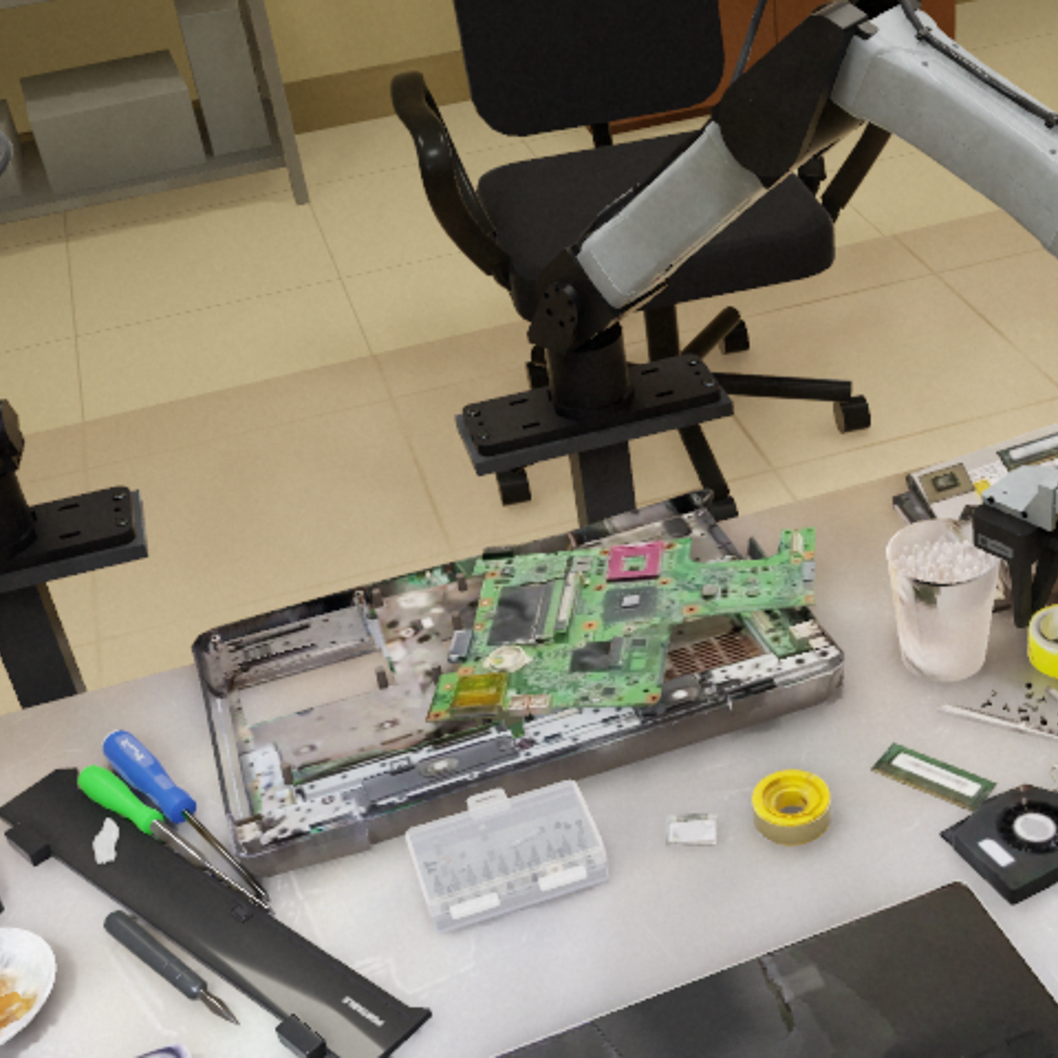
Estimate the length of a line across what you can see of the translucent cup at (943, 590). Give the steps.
Real size ≈ 10.1 cm
Edge pixels: (943, 518), (943, 681)
Apparent size = 681 - 518 = 163 px
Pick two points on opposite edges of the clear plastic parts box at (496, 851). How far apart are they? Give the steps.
Real size ≈ 9.9 cm
Edge pixels: (418, 877), (592, 821)
Apparent size = √((592 - 418)² + (877 - 821)²) = 183 px
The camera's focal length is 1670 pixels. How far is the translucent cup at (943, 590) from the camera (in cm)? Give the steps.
Depth = focal length × real size / apparent size = 1670 × 10.1 / 163 = 103.5 cm
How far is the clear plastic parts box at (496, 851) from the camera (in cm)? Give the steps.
Depth = focal length × real size / apparent size = 1670 × 9.9 / 183 = 90.3 cm
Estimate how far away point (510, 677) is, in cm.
103.6
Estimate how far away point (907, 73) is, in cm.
96.3
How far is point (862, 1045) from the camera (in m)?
0.801
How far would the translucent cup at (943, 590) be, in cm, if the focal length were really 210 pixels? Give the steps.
Depth = focal length × real size / apparent size = 210 × 10.1 / 163 = 13.0 cm
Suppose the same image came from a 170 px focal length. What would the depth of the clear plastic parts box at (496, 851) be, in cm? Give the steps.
Depth = focal length × real size / apparent size = 170 × 9.9 / 183 = 9.2 cm
